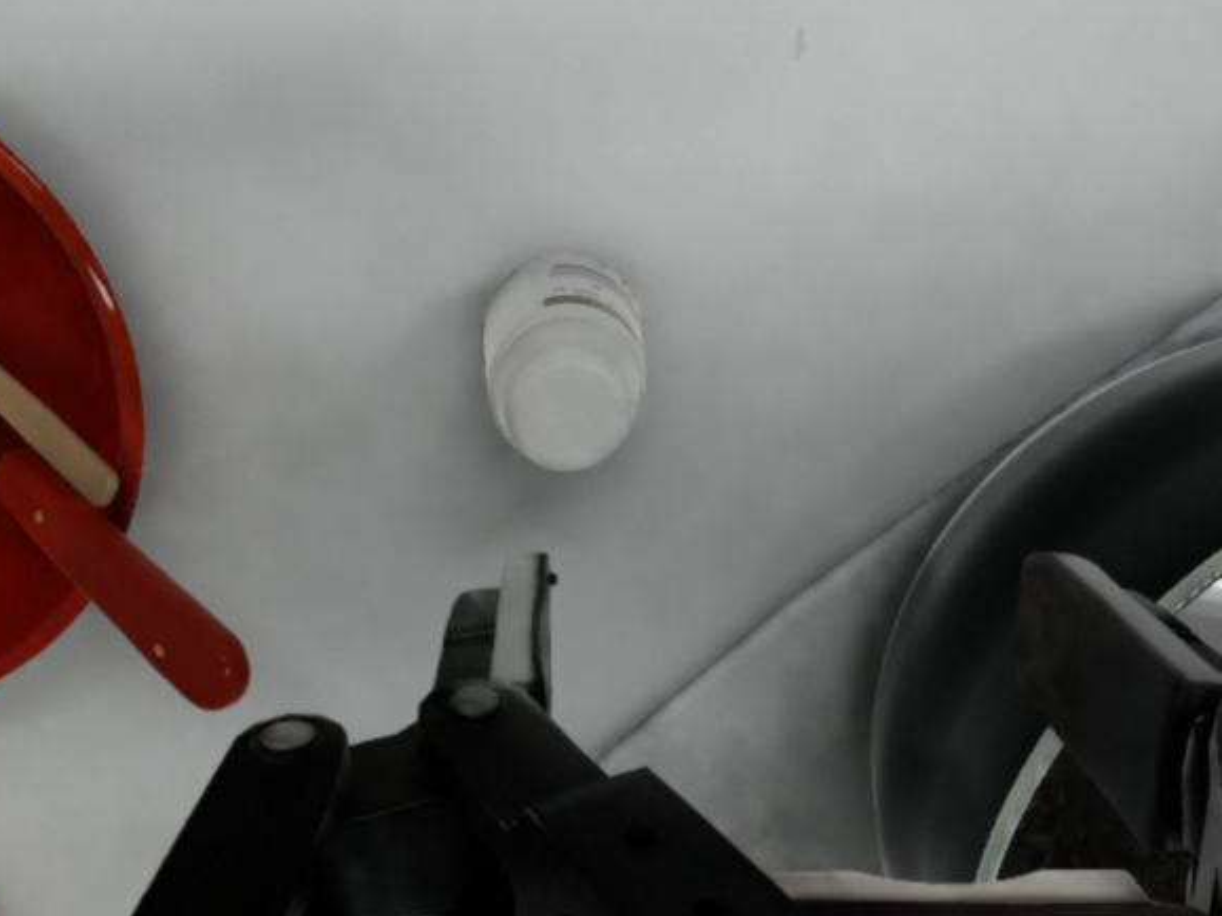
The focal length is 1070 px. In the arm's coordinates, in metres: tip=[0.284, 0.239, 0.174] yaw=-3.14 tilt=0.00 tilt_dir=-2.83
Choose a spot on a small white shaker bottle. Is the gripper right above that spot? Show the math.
Small white shaker bottle: pixel (549, 391)
Spot straight below the gripper: (671, 361)
Gap right in the picture ~ -0.034 m
Gap up in the picture ~ 0.012 m (measured parallel to the ground, though from here the point appears below the landing spot)
Picture right, in the arm's axes = (cos(yaw), sin(yaw)) = (cos(-3.14), sin(-3.14)) = (-1.000, -0.002)
Picture up, in the arm's axes = (-sin(yaw), cos(yaw)) = (0.002, -1.000)
Move = gap right * picture right + gap up * picture up = -0.034 * (-1.000, -0.002) + 0.012 * (0.002, -1.000) = (0.034, -0.012) m
Target = tip + move = (0.284, 0.239) + (0.034, -0.012) = (0.318, 0.227) m
Distance to move = sqrt(0.034**2 + (-0.012)**2) = 0.036 m
Lined up (within 0.02 m)? 0.036 >= 0.02, so no
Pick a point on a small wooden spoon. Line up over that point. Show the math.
Small wooden spoon: pixel (32, 418)
Spot straight below the gripper: (671, 361)
Gap right in the picture ~ -0.156 m
Gap up in the picture ~ -0.001 m
Picture right, in the arm's axes = (cos(yaw), sin(yaw)) = (cos(-3.14), sin(-3.14)) = (-1.000, -0.002)
Picture up, in the arm's axes = (-sin(yaw), cos(yaw)) = (0.002, -1.000)
Move = gap right * picture right + gap up * picture up = -0.156 * (-1.000, -0.002) + (-0.001) * (0.002, -1.000) = (0.156, 0.001) m
Target = tip + move = (0.284, 0.239) + (0.156, 0.001) = (0.440, 0.240) m
Distance to move = sqrt(0.156**2 + 0.001**2) = 0.156 m
Already lined up (within 0.02 m)? 0.156 >= 0.02, so no
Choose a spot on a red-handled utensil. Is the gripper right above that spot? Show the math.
Red-handled utensil: pixel (184, 638)
Spot straight below the gripper: (671, 361)
Gap right in the picture ~ -0.110 m
Gap up in the picture ~ -0.036 m
Picture right, in the arm's axes = (cos(yaw), sin(yaw)) = (cos(-3.14), sin(-3.14)) = (-1.000, -0.002)
Picture up, in the arm's axes = (-sin(yaw), cos(yaw)) = (0.002, -1.000)
Move = gap right * picture right + gap up * picture up = -0.110 * (-1.000, -0.002) + (-0.036) * (0.002, -1.000) = (0.110, 0.036) m
Target = tip + move = (0.284, 0.239) + (0.110, 0.036) = (0.394, 0.275) m
Distance to move = sqrt(0.110**2 + 0.036**2) = 0.116 m
Lined up (within 0.02 m)? 0.116 >= 0.02, so no
